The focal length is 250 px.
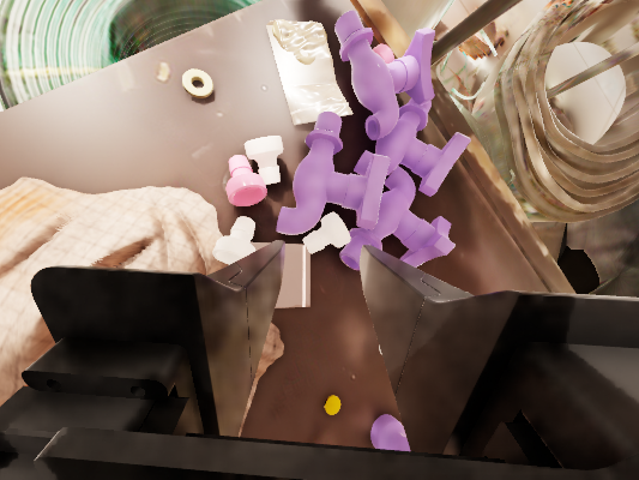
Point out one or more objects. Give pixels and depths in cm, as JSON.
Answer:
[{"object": "purple plastic tap", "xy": [416, 79], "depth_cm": 19.9}, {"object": "white nozzle", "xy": [241, 240], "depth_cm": 13.9}, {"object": "pink nozzle", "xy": [253, 191], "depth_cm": 16.4}]

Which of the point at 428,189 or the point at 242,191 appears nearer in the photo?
the point at 242,191

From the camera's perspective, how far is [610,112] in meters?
0.703

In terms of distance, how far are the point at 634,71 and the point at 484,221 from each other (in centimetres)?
43.0

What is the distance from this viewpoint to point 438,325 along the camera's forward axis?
5.8 cm

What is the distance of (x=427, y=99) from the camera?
20.3 centimetres

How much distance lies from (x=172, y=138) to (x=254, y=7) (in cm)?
12.5

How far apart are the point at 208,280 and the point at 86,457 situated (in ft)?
0.080

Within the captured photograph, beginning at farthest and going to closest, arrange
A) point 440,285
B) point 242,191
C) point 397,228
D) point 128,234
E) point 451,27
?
point 451,27 → point 397,228 → point 242,191 → point 128,234 → point 440,285

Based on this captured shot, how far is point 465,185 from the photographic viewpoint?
259mm

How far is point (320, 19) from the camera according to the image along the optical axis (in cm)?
20.9

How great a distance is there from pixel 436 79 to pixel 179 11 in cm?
23.3

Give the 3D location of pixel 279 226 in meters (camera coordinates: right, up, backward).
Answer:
(-0.027, 0.009, -0.158)

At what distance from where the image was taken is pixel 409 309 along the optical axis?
0.230ft

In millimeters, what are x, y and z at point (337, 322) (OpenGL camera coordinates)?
(12, -60, -185)

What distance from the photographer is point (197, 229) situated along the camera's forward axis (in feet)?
0.479

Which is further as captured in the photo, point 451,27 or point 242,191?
point 451,27

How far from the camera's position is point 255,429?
153mm
